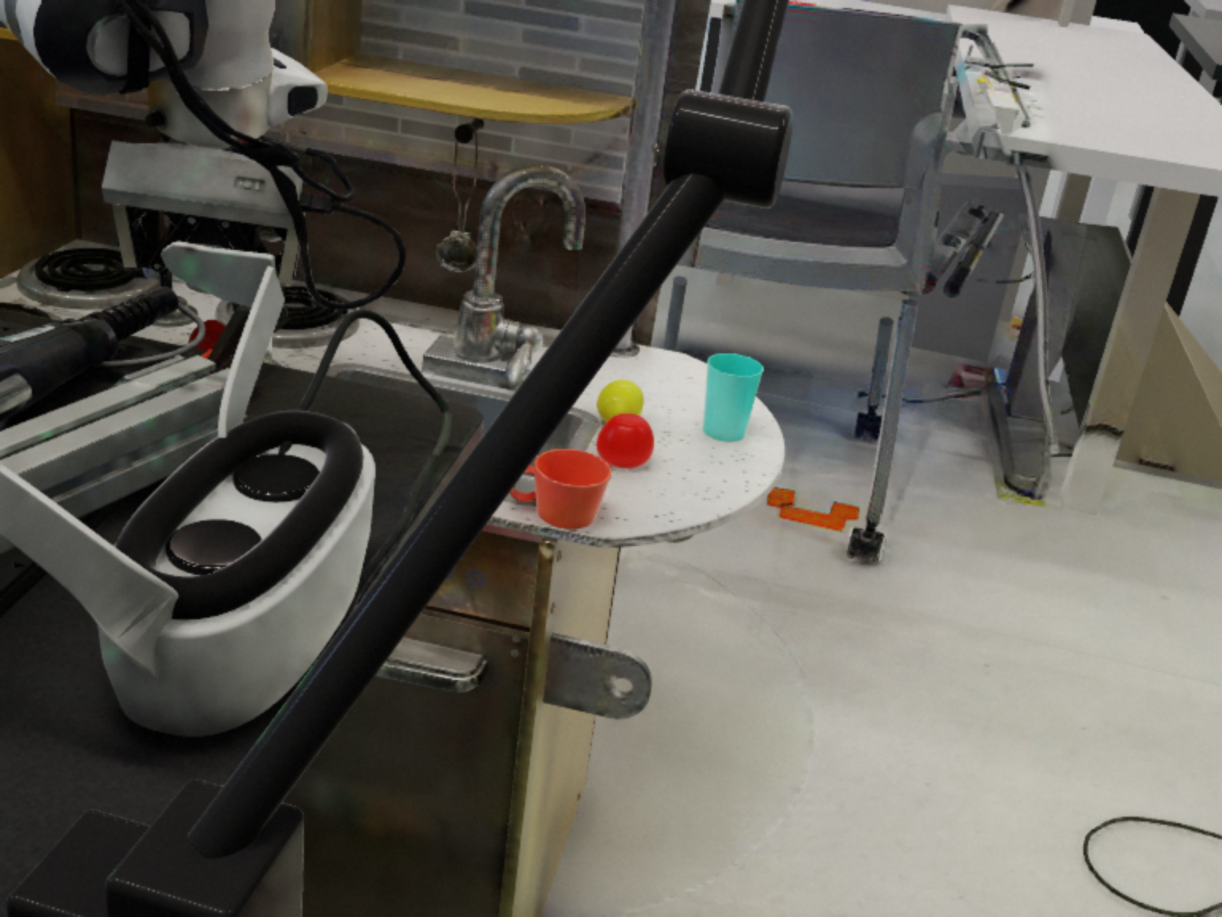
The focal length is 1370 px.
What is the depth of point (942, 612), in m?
2.070
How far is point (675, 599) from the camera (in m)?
2.012
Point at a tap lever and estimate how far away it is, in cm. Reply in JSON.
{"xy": [521, 336], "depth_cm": 123.5}
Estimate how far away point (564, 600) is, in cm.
113.6
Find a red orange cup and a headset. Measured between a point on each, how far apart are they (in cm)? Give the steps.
Red orange cup: at (565, 478), depth ≈ 106.1 cm
Headset: at (252, 561), depth ≈ 55.4 cm
Gap across the image ≈ 11.3 cm
Depth gap = 106.1 − 55.4 = 50.7 cm
Total distance = √(gap across the image² + depth gap²) = √(11.3² + 50.7²) = 51.9 cm
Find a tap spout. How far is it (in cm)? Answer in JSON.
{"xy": [482, 257], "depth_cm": 120.9}
